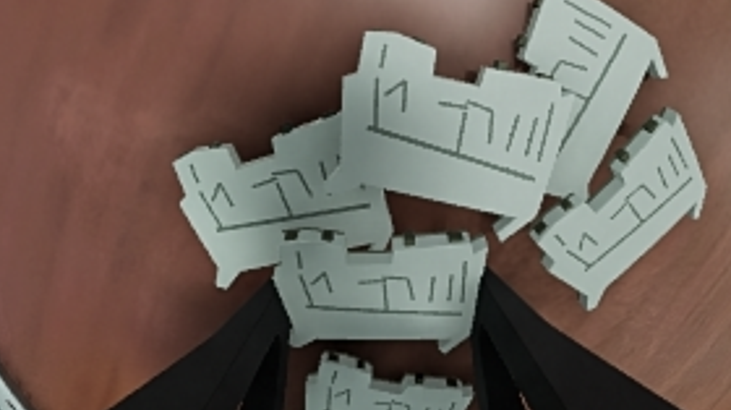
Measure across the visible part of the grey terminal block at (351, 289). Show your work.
Actual size ≈ 4.6 cm
Opposite edges: (277, 288), (477, 291)
Size in the image = sqrt((477 - 277)^2 + (291 - 288)^2) = 200 px
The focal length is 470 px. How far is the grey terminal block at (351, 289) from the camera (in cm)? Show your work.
Depth = focal length * actual size / size in the image = 470 * 4.6 / 200 = 10.8 cm
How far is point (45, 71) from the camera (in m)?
0.099
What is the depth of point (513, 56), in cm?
10.2
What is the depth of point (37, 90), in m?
0.100
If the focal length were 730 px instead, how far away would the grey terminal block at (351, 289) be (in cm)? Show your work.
Depth = focal length * actual size / size in the image = 730 * 4.6 / 200 = 16.8 cm
